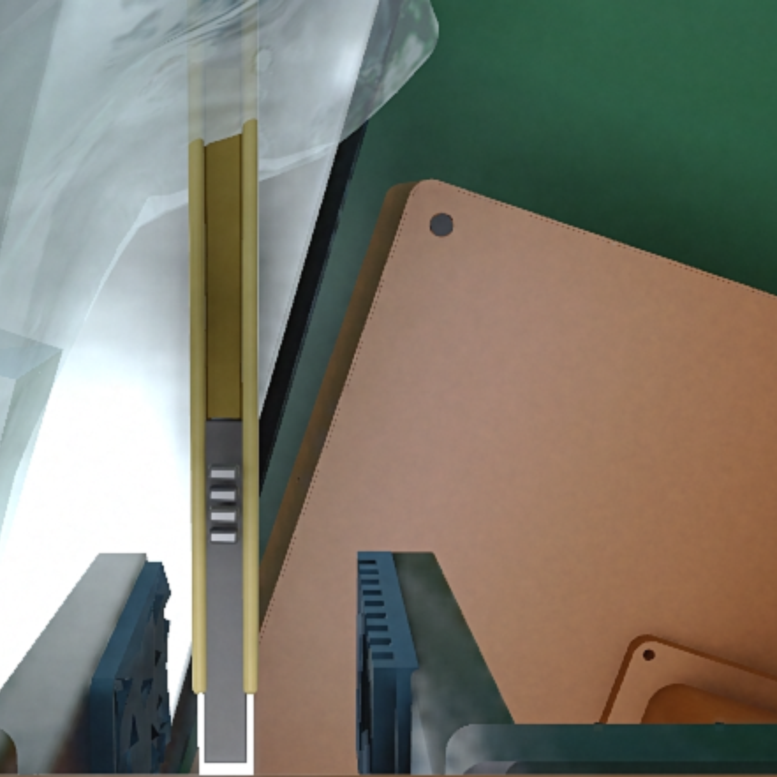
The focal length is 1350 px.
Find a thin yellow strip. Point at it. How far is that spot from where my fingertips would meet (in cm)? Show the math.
Where the fingertips would meet: at (266, 649), depth ≈ 15.9 cm
Thin yellow strip: at (229, 680), depth ≈ 21.8 cm
Ahead = object depth - fingertip depth = 21.8 - 15.9 = 5.9 cm
Right of the fingertips ≈ -0.8 cm
Down from the fingertips ≈ 1.5 cm
Total distance = √(ahead² + right² + down²) = √(5.9² + (-0.8)² + 1.5²) = 6.1 cm
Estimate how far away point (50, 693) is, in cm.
11.2
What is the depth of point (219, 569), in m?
0.215
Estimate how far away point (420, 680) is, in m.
0.115
